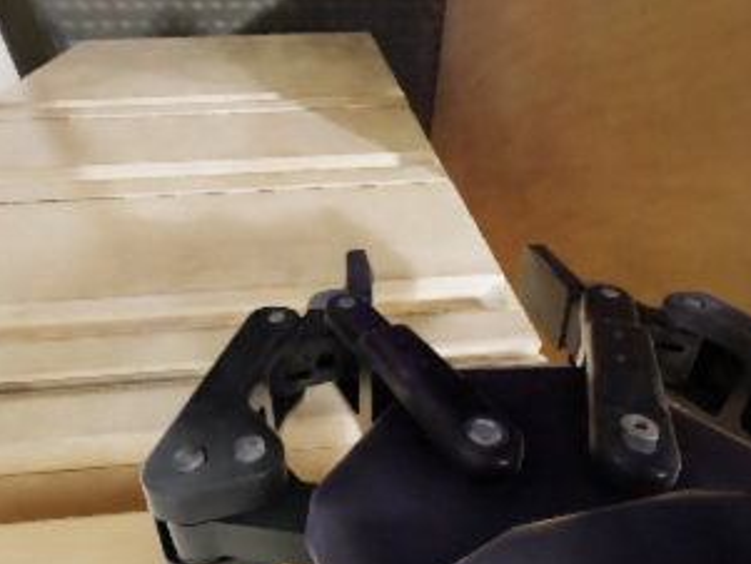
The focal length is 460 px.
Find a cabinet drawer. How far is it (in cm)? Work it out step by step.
Location: (255, 86)
Opposite edges: (17, 81), (388, 68)
Apparent span = sqrt((388 - 17)^2 + (81 - 68)^2) = 371 px
Real span ≈ 38.2 cm
Distance = focal length * real span / apparent span = 460 * 38.2 / 371 = 47.4 cm
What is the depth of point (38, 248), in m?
0.235
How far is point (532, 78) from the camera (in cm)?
38.5
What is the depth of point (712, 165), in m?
0.214
